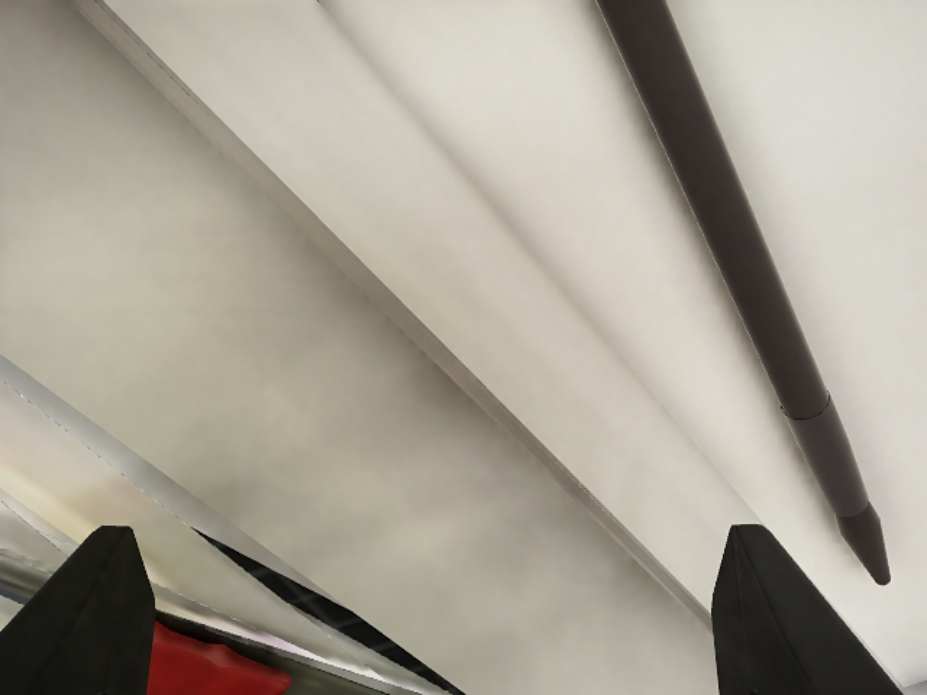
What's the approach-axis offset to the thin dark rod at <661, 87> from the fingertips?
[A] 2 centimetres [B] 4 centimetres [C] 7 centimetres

B

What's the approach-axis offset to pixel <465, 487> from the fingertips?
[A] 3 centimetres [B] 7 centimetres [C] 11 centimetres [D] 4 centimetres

D

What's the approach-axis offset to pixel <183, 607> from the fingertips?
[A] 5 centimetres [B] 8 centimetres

A

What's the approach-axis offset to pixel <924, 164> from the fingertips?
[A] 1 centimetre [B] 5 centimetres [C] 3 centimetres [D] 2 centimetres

B

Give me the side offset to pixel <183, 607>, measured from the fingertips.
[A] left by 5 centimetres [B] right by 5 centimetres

A

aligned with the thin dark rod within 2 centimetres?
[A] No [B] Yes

A

